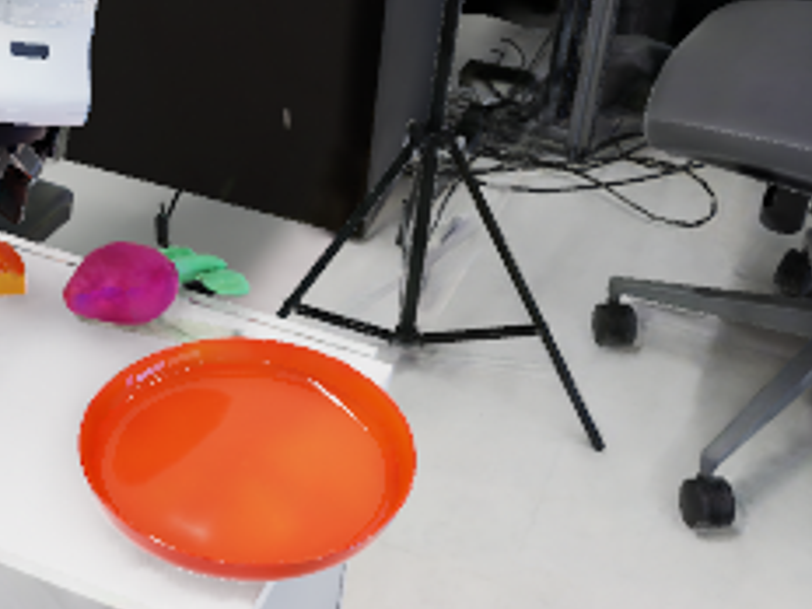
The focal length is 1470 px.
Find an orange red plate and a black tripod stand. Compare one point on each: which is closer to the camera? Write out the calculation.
Orange red plate: at (281, 414), depth: about 84.1 cm
Black tripod stand: at (407, 334), depth: about 215.7 cm
Compare the depths: 84.1 < 215.7
Answer: orange red plate
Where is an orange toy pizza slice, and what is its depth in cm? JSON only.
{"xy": [1, 264], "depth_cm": 92.9}
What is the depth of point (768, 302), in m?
2.100
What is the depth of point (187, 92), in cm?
246.7
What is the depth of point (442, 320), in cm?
229.2
